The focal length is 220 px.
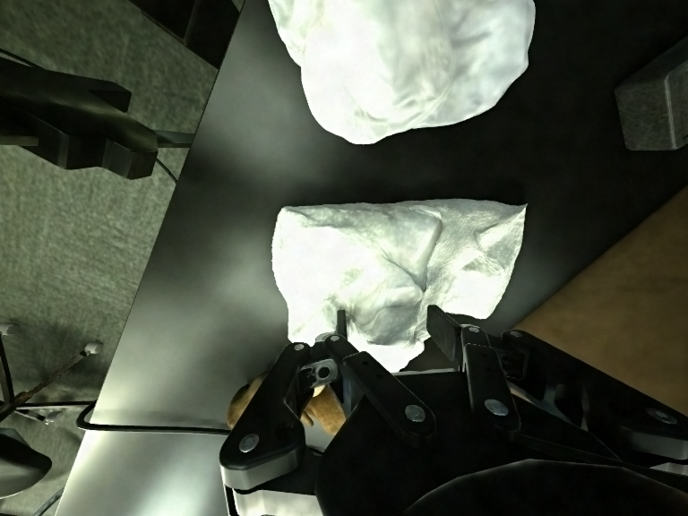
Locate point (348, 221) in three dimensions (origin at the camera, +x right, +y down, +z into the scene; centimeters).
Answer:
(0.3, -2.7, 16.5)

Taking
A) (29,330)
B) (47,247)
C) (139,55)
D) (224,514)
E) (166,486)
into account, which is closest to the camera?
(166,486)

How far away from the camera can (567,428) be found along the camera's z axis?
0.066 m

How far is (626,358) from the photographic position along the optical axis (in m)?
0.170

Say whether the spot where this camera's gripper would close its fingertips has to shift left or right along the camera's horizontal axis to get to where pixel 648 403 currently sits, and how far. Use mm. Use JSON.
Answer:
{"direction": "right", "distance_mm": 66}

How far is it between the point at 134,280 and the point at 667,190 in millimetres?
1529

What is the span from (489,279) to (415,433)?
6.72 inches

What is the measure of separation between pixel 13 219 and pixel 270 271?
57.06 inches

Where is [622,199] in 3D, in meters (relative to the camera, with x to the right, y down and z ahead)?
(0.244, -0.052, 0.193)

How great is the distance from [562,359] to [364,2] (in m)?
0.159

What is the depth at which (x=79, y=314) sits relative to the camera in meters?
1.107

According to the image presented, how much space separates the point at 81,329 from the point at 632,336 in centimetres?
189.6

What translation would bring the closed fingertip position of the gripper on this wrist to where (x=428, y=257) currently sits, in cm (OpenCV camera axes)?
(3.4, -4.5, 0.2)

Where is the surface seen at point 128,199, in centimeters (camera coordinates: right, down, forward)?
(-85.6, -23.3, 87.4)

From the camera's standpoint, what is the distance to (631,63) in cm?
15.1

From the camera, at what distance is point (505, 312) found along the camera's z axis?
24.5 cm

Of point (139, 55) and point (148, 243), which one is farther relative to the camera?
point (148, 243)

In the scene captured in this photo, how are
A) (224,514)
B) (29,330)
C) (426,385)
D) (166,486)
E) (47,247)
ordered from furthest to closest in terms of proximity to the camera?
(29,330), (47,247), (224,514), (166,486), (426,385)

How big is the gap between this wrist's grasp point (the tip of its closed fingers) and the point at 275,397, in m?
0.105

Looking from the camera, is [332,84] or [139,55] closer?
[332,84]

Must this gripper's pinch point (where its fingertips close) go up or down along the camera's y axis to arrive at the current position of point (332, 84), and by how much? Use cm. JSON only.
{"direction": "up", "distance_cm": 12.1}

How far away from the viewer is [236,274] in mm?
212

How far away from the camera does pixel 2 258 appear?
96.3cm

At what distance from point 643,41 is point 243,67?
0.267 meters

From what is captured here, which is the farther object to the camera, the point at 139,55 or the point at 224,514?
the point at 139,55

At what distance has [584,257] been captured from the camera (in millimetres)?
217

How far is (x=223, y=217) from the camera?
18.8 cm
